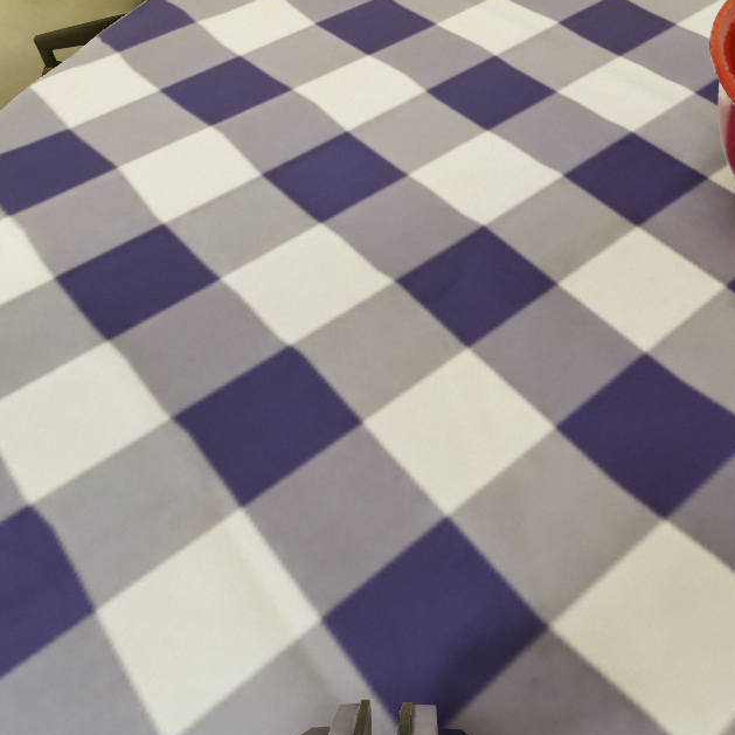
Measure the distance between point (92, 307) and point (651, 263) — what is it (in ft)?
0.638

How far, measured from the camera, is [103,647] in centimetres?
18.0

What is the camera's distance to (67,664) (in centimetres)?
17.9

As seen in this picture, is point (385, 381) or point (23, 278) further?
point (23, 278)

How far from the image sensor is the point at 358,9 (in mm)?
368

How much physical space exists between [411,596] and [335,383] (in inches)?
2.84

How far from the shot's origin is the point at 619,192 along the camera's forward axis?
0.886ft

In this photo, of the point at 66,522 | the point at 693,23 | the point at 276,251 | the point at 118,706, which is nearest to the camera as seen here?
the point at 118,706

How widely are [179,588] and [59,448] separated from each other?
0.202 feet

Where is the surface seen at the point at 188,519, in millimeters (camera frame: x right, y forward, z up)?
(-49, 200, -42)

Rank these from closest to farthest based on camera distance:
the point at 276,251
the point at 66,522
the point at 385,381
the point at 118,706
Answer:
the point at 118,706, the point at 66,522, the point at 385,381, the point at 276,251

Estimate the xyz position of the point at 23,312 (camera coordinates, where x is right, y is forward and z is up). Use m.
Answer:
(-0.116, 0.253, 0.018)

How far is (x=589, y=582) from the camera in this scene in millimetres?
178

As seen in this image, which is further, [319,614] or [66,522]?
[66,522]

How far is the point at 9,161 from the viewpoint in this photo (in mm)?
306

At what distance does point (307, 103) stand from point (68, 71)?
116 millimetres

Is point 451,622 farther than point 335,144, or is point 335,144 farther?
point 335,144

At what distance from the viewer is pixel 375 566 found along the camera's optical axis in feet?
0.612

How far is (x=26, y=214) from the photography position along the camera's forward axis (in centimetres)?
28.5

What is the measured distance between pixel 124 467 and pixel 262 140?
0.157 metres

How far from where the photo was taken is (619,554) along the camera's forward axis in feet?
0.598

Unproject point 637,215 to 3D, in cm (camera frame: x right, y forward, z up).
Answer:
(10.2, 26.1, 5.7)

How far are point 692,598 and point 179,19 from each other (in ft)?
1.160
